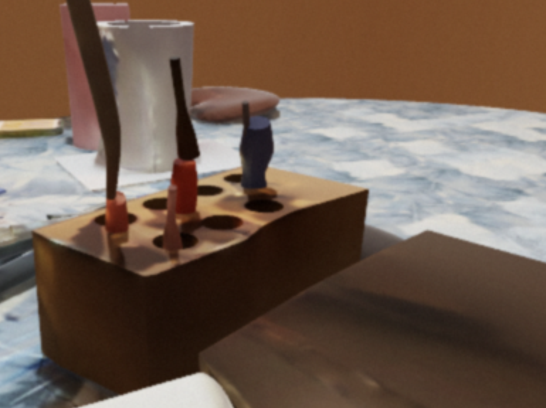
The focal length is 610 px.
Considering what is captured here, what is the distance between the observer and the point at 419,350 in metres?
0.248

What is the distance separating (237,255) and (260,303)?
0.151ft

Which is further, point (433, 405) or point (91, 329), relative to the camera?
point (91, 329)

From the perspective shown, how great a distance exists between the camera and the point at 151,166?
0.660 m

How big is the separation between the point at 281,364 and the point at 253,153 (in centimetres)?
15.6

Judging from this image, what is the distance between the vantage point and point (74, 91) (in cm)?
75.3

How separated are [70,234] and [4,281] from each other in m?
0.120

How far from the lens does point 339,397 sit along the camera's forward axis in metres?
0.218

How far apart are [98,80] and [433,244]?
0.695ft

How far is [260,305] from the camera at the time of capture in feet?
1.095

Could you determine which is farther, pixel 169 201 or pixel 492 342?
pixel 169 201

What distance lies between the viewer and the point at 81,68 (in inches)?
29.05

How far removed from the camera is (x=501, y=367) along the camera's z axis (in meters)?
0.236

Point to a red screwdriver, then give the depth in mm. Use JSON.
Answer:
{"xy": [183, 172], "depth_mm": 323}

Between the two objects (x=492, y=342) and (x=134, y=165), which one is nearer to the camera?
(x=492, y=342)

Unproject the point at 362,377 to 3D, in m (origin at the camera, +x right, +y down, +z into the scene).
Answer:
(0.034, 0.067, 0.230)

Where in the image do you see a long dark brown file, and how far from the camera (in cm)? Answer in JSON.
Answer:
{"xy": [90, 33], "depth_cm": 23.6}

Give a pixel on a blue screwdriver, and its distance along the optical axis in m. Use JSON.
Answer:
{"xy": [257, 148], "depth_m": 0.361}

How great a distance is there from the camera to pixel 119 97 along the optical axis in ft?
2.092

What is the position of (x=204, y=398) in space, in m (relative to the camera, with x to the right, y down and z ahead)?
(-0.024, 0.069, 0.211)
